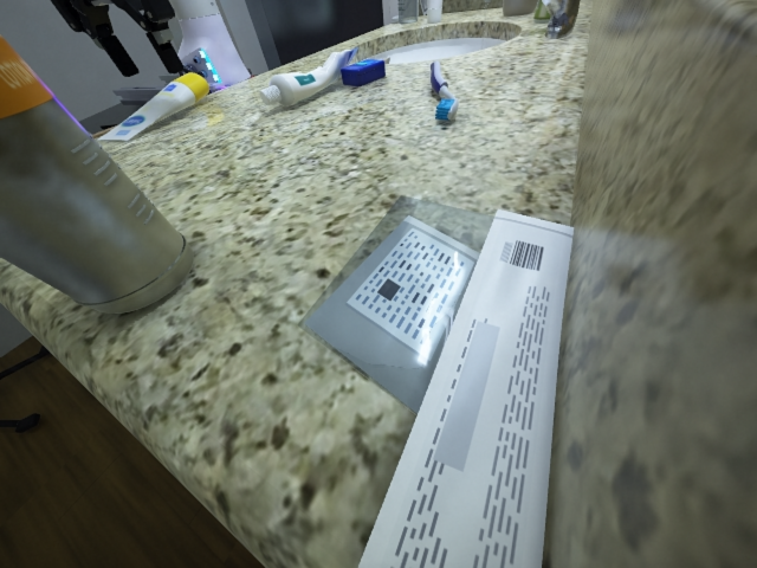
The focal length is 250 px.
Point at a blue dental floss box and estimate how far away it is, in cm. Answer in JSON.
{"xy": [357, 77], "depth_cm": 33.5}
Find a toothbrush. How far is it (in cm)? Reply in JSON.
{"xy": [444, 110], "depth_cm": 22.6}
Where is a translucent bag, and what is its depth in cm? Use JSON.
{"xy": [394, 339], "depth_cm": 9.2}
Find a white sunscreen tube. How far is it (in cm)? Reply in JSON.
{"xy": [186, 88], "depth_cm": 35.7}
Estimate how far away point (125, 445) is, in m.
0.88
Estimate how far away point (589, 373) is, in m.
0.06
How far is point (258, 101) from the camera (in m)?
0.36
